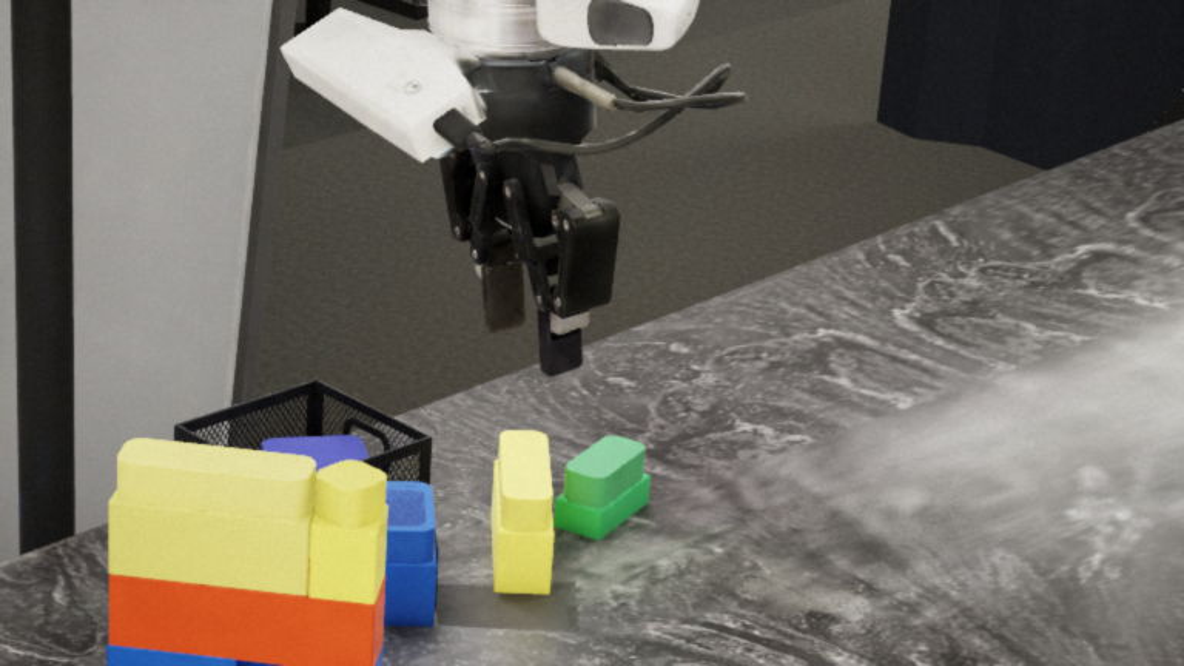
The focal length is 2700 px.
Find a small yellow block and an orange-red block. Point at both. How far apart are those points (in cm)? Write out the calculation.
Small yellow block: pixel (343, 500), depth: about 124.3 cm
Orange-red block: pixel (258, 639), depth: about 127.6 cm
Gap in the image plane: about 8.0 cm
Depth gap = 127.6 - 124.3 = 3.3 cm
Total distance = sqrt(gap in the image plane^2 + depth gap^2) = sqrt(8.0^2 + 3.3^2) = 8.7 cm
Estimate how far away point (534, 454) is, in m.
1.555
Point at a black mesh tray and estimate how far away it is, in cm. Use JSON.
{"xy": [315, 403], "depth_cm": 163.0}
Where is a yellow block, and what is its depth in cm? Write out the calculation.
Location: (207, 491)
Edge pixels: (108, 503), (311, 526)
Size in the image = sqrt((311 - 108)^2 + (526 - 503)^2) = 204 px
True size: about 9.6 cm
Depth = focal length * true size / size in the image = 2700 * 9.6 / 204 = 127.1 cm
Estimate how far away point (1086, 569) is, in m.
1.598
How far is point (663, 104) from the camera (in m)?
1.238
